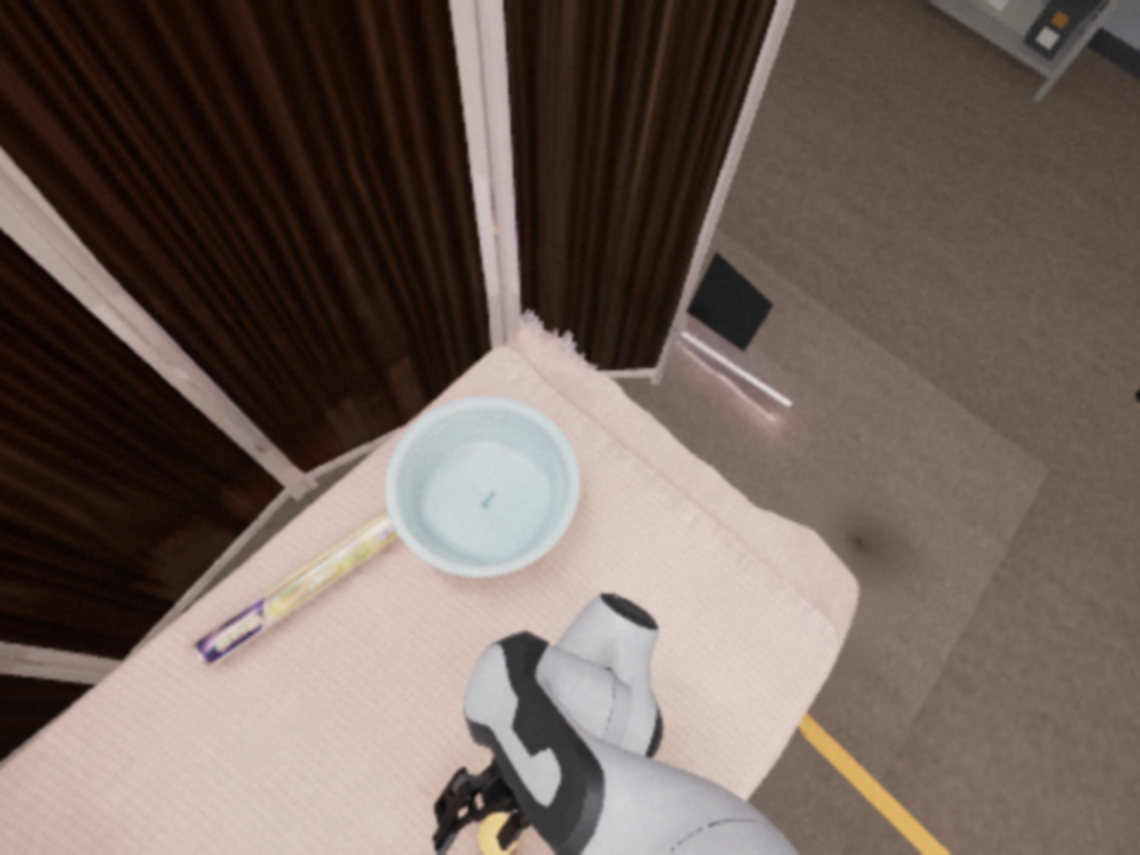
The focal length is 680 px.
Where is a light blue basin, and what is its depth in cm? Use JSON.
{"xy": [447, 497], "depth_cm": 100.1}
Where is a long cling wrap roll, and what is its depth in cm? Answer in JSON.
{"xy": [229, 640], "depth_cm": 86.0}
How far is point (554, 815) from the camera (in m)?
0.431
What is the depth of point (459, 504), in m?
0.999
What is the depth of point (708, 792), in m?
0.422
